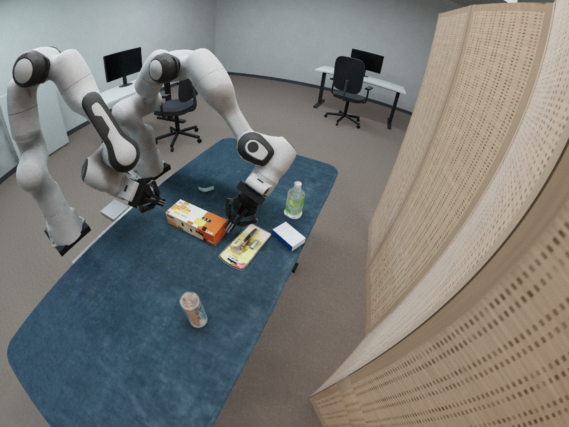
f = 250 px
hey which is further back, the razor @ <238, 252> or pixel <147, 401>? the razor @ <238, 252>
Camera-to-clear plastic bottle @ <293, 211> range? approximately 91.9 cm
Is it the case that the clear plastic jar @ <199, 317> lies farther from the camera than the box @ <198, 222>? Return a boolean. false
